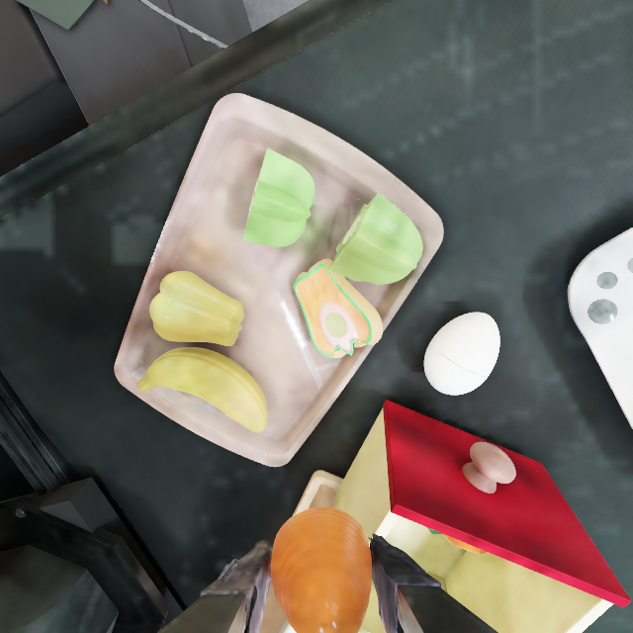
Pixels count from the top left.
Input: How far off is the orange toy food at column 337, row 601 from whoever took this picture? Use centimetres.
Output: 8.5 cm
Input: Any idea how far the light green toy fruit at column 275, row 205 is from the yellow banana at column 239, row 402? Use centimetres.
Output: 12.9 cm
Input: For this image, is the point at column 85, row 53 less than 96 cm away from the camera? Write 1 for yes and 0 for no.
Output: 1
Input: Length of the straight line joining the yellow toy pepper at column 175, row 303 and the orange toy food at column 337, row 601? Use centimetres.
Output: 18.1 cm
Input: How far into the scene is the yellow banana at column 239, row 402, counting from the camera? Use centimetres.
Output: 23.3 cm
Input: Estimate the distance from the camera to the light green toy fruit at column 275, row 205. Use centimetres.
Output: 17.4 cm
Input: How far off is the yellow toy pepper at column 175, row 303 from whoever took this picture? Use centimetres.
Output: 22.1 cm
